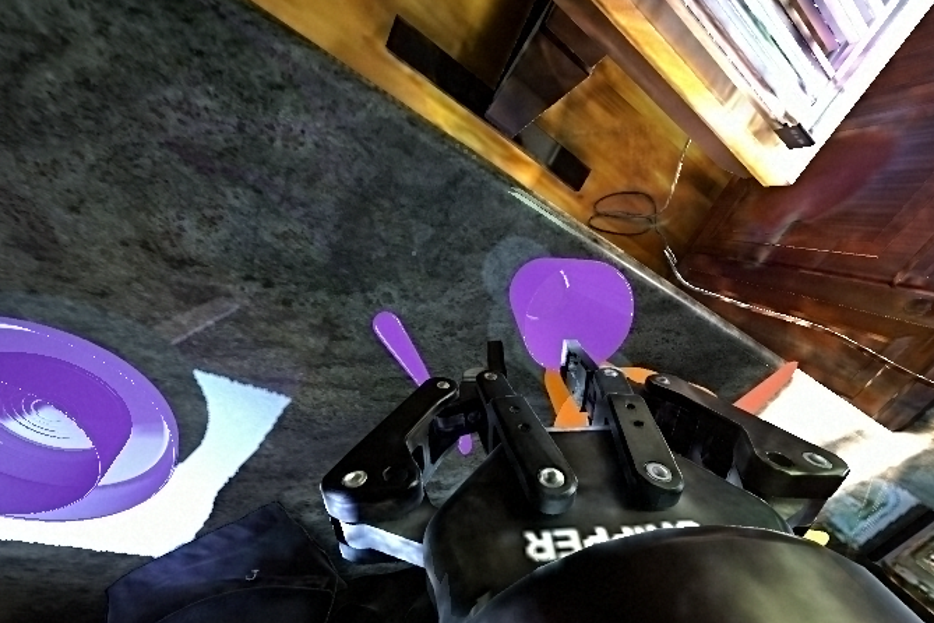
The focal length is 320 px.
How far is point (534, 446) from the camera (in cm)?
8.2
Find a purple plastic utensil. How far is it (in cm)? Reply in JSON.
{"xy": [409, 355], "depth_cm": 28.1}
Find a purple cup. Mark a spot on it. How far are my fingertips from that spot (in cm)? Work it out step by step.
Where the fingertips would meet: pixel (530, 356), depth ~ 17.2 cm
Purple cup: pixel (599, 289), depth ~ 24.0 cm
Forward = object depth - fingertip depth = 24.0 - 17.2 = 6.8 cm
Right of the fingertips ~ 6.0 cm
Down from the fingertips ~ -5.1 cm
Distance = sqrt(forward**2 + right**2 + down**2) = sqrt(6.8**2 + 6.0**2 + (-5.1)**2) = 10.4 cm
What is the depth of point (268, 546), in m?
0.35
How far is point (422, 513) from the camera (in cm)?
8.0
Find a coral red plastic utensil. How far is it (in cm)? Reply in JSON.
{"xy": [765, 391], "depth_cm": 19.5}
